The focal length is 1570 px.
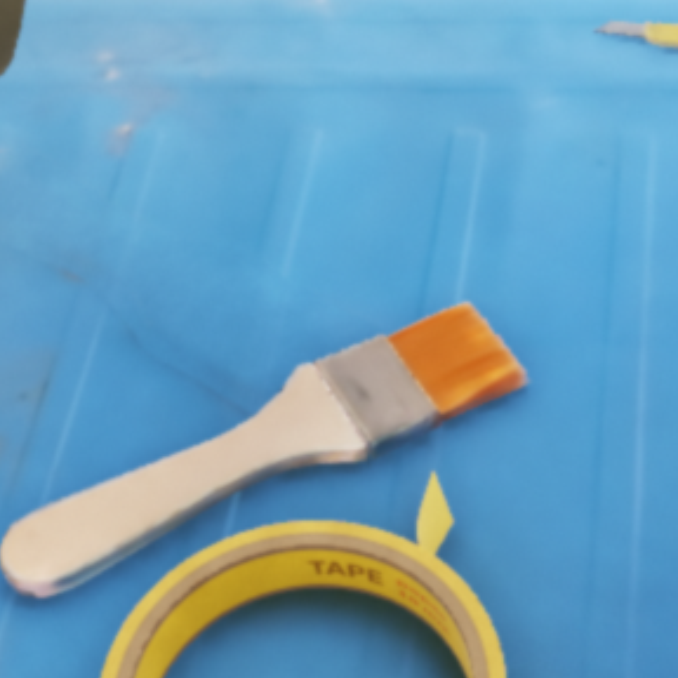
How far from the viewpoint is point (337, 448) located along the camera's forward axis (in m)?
0.391

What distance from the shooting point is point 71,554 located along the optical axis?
0.378m

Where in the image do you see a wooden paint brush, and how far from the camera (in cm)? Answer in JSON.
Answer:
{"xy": [356, 403], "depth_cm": 39.9}

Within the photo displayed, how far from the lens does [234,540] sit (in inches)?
14.18

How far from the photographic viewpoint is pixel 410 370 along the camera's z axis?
0.405 metres

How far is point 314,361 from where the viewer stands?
0.410m

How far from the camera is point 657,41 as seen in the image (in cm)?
48.7

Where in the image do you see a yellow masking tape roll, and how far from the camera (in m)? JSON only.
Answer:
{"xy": [255, 575], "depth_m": 0.363}

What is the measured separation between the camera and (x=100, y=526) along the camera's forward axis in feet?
1.256

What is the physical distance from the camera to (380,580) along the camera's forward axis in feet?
1.183
